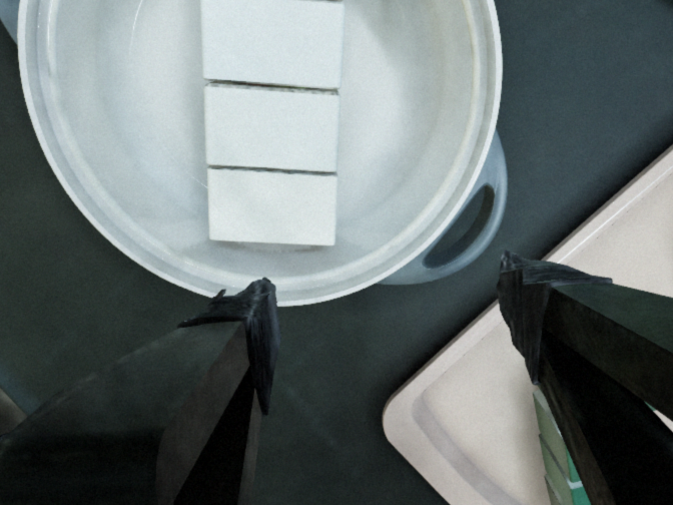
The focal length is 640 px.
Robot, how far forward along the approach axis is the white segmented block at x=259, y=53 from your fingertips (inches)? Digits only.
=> 2.1
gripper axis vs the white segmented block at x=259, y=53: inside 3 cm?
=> No.
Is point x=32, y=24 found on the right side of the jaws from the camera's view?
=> No.
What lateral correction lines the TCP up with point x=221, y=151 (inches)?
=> 1.6 left
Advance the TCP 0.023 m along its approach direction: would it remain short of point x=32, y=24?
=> Yes.
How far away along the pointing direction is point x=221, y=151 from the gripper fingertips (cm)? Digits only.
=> 4.8
